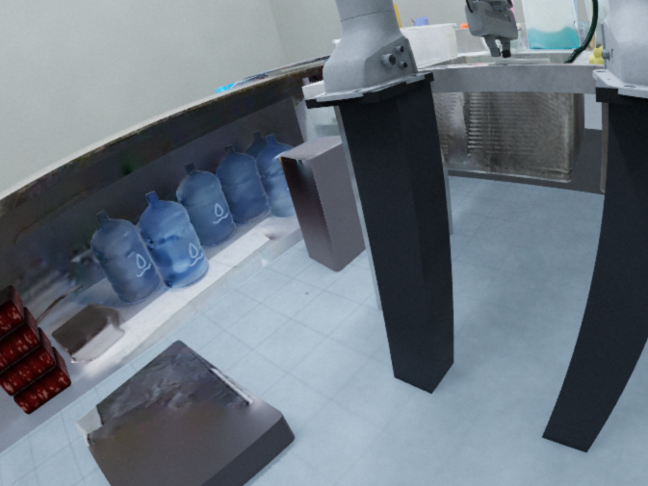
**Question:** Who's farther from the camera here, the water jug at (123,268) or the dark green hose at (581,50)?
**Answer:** the water jug

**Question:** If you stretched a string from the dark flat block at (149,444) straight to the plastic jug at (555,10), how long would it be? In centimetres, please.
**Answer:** 184.6 centimetres

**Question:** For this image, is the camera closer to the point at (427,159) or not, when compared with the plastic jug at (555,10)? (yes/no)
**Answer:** yes

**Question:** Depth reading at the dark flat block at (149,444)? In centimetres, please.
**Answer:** 88.6 centimetres

